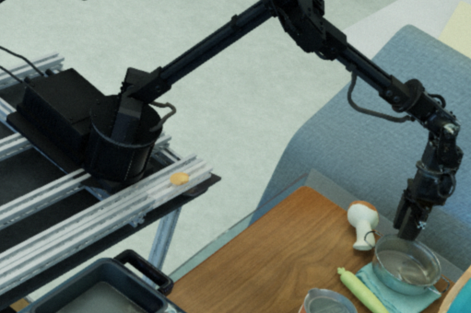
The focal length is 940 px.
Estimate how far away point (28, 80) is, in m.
1.335
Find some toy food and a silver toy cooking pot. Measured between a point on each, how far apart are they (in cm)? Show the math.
Toy food: pixel (359, 215), depth ≈ 135.3 cm
Silver toy cooking pot: pixel (414, 274), depth ≈ 132.9 cm
Gap in the image plane ≈ 11.2 cm
Depth gap = 135.3 − 132.9 = 2.4 cm
Total distance = √(gap in the image plane² + depth gap²) = √(11.2² + 2.4²) = 11.5 cm
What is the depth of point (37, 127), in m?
1.320
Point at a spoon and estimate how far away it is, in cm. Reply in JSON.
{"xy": [366, 294], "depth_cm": 125.5}
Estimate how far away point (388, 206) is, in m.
1.461
